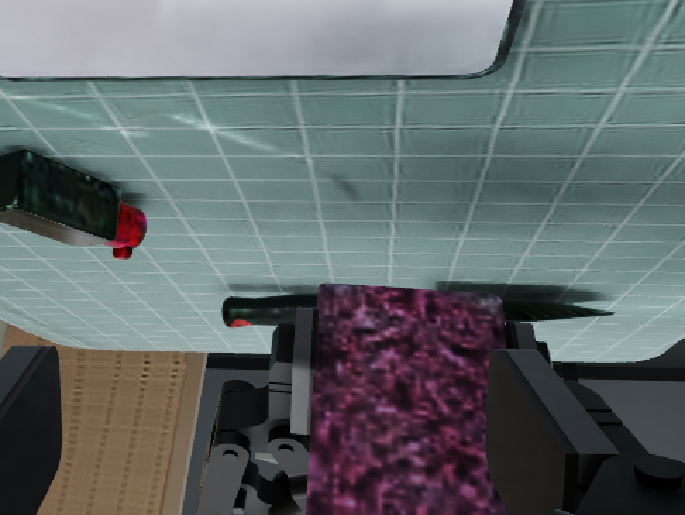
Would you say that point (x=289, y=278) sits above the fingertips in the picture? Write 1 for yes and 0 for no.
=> 1.
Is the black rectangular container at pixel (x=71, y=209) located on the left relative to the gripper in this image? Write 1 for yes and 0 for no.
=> 1
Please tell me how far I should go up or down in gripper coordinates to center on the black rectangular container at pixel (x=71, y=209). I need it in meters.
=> The gripper should go 0.047 meters down.
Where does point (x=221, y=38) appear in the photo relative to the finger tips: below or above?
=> Point (x=221, y=38) appears above the finger tips in the photo.
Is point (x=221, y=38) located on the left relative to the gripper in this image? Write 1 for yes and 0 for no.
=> 1
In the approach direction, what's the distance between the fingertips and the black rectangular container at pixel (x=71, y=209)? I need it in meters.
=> Around 0.344 meters forward.
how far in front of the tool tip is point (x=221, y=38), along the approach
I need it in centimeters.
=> Estimated 21.0 centimeters.
